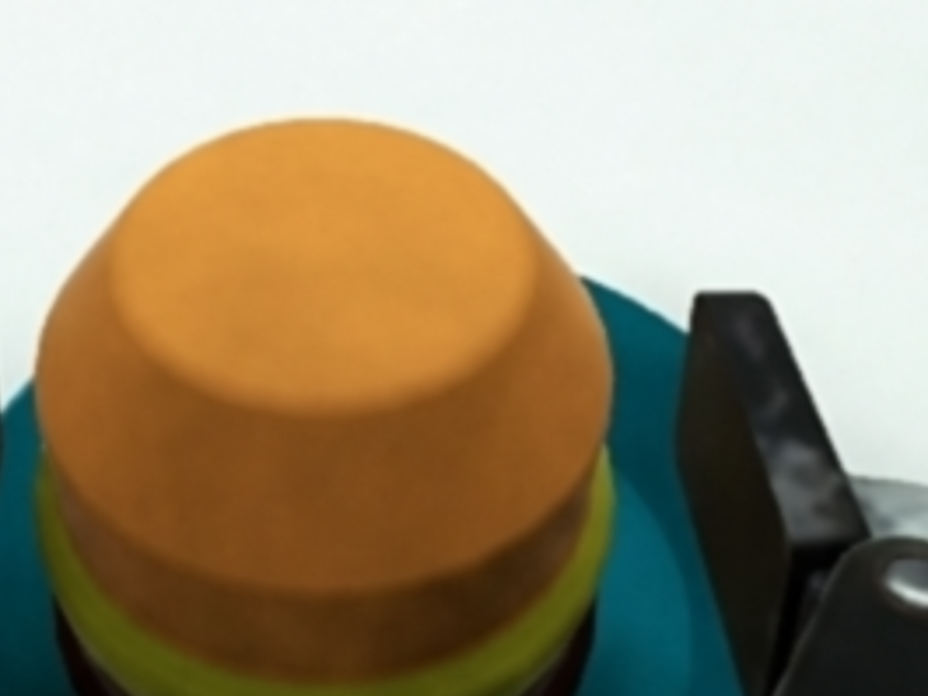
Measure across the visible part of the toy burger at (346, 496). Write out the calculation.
Real size ≈ 5.2 cm
Edge pixels: (35, 504), (612, 491)
Apparent size = √((612 − 35)² + (504 − 491)²) = 577 px
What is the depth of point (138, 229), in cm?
13.7
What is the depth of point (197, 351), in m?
0.13
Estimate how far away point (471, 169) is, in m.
0.14
